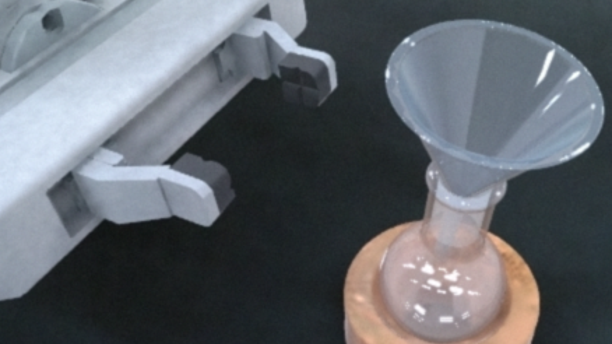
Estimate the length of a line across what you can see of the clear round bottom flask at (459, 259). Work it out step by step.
Physical size ≈ 4.5 cm
Endpoints: (392, 240), (505, 273)
Size in the image = √((505 - 392)² + (273 - 240)²) = 118 px
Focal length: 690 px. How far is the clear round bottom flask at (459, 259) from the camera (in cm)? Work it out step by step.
Distance = focal length × physical size / size in the image = 690 × 4.5 / 118 = 26.3 cm
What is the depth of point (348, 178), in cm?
37.0
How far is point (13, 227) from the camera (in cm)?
21.9
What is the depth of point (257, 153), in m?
0.385
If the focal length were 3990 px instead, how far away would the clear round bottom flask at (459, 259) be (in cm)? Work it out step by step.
Distance = focal length × physical size / size in the image = 3990 × 4.5 / 118 = 152.2 cm
